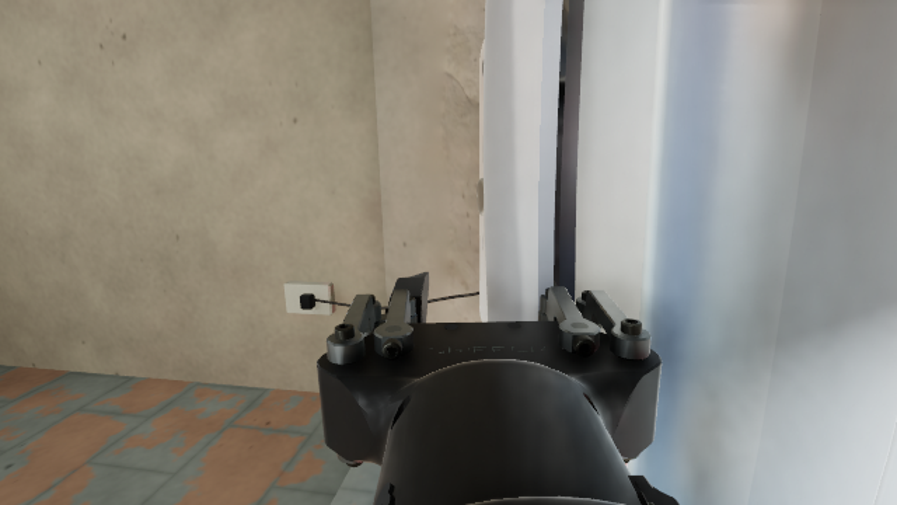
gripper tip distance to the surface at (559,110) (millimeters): 363
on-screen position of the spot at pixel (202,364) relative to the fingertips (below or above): below
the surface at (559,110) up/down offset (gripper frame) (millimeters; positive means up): 109
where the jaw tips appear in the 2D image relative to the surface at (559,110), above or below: below
